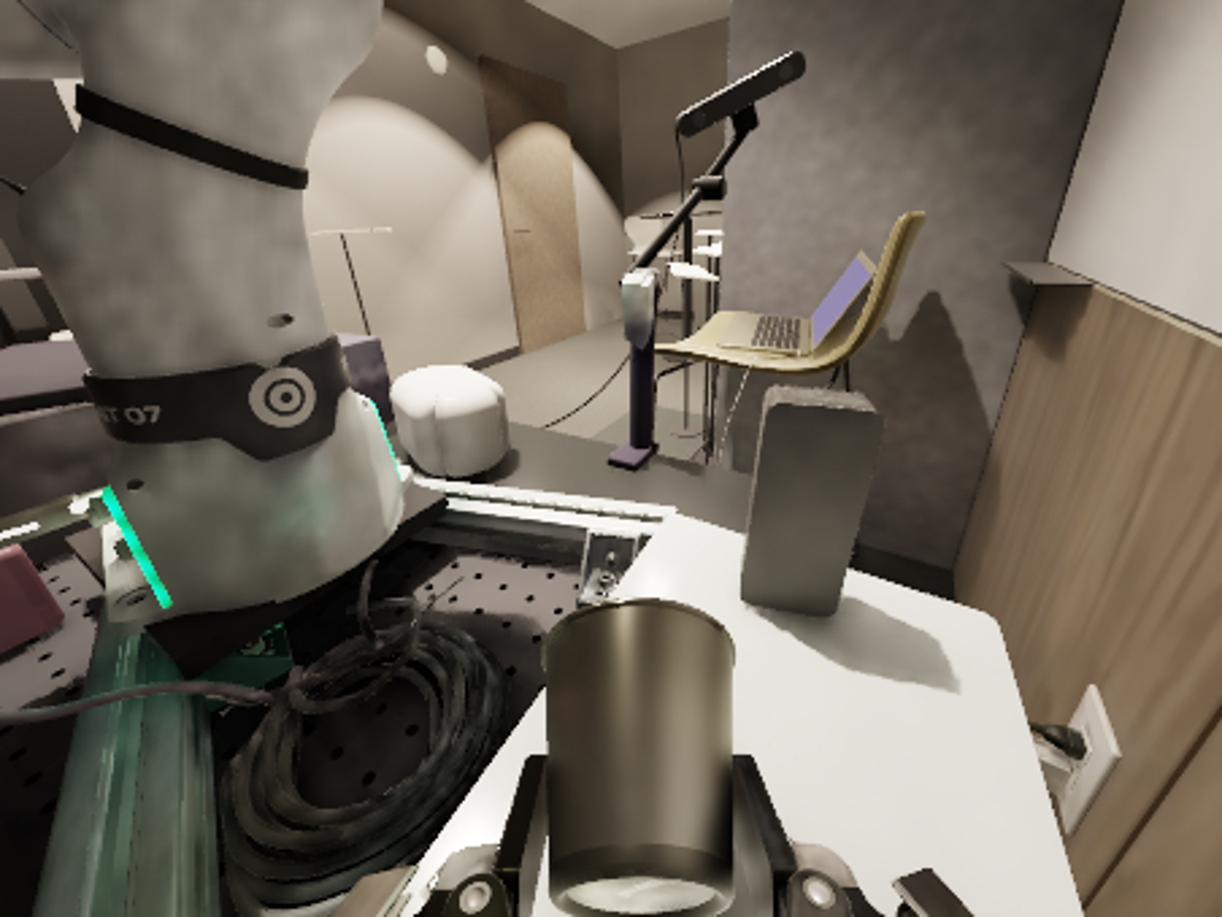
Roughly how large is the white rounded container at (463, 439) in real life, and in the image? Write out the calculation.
True size ≈ 12.9 cm
Opposite edges: (397, 431), (505, 409)
Size in the image = √((505 − 397)² + (431 − 409)²) = 110 px
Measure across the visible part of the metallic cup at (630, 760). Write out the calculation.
True size ≈ 5.2 cm
Opposite edges: (549, 760), (732, 760)
Size in the image = 732 − 549 = 183 px
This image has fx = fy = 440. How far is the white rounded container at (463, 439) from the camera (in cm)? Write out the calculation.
Depth = focal length × true size ÷ size in the image = 440 × 12.9 ÷ 110 = 51.6 cm
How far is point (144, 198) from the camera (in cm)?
19.6
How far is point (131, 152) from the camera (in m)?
0.188
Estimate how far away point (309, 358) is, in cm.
25.9
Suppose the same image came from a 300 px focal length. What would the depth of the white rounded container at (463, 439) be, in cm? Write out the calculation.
Depth = focal length × true size ÷ size in the image = 300 × 12.9 ÷ 110 = 35.2 cm
